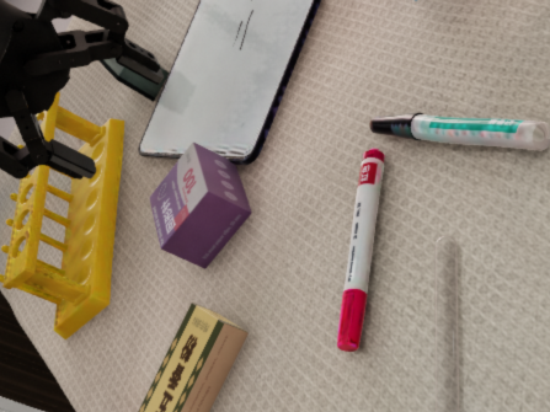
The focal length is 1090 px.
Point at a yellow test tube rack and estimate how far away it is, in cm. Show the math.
Position in the image: (95, 241)
Endpoints: (16, 208), (115, 224)
Size in the image = sqrt((115 - 16)**2 + (224 - 208)**2) = 100 px
Real size ~ 9.6 cm
Depth = focal length * real size / size in the image = 1090 * 9.6 / 100 = 104.6 cm
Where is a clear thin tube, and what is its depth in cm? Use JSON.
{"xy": [447, 285], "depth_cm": 63.1}
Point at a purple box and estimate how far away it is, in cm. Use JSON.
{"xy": [195, 183], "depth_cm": 86.0}
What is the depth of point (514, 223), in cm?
62.4
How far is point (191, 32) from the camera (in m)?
1.081
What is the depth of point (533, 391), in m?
0.565
